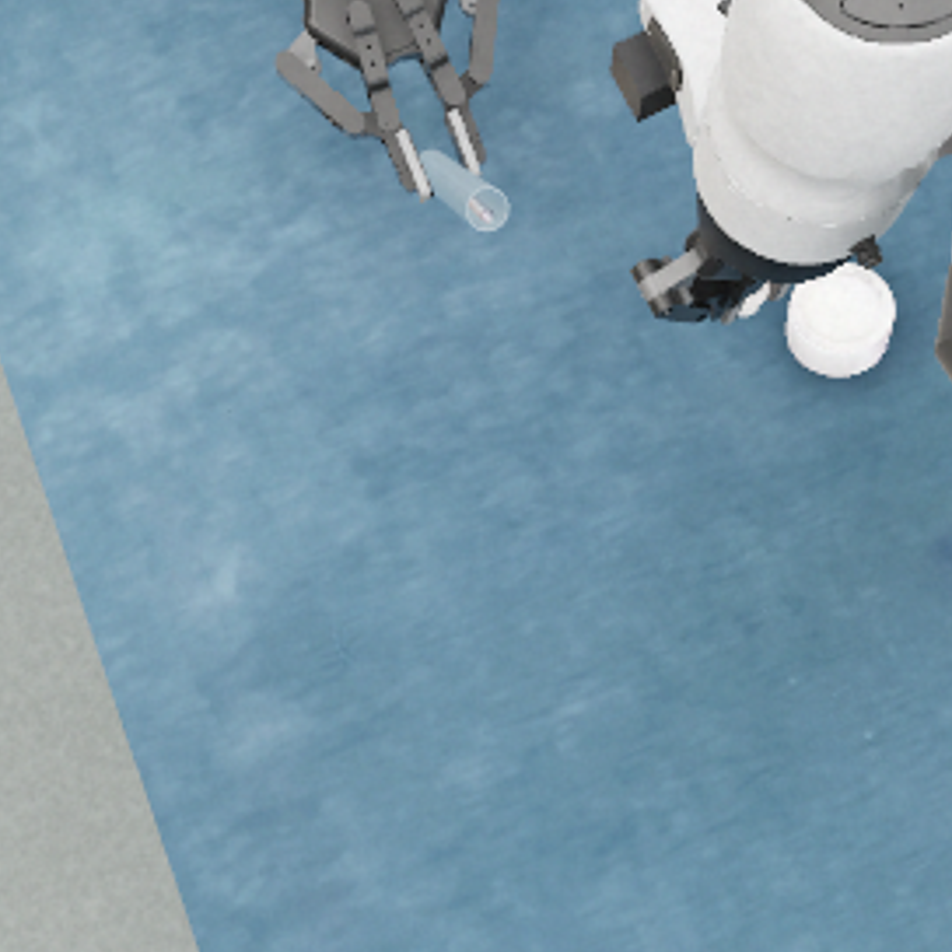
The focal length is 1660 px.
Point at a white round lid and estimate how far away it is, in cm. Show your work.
Location: (852, 309)
Endpoints: (791, 307), (890, 332)
Size in pixels = √((890 - 791)² + (332 - 307)²) = 102 px
True size ≈ 5.7 cm
Depth = focal length · true size / size in pixels = 1660 · 5.7 / 102 = 92.8 cm
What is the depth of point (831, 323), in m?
0.953
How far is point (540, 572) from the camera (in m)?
0.950
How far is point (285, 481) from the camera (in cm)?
98.7
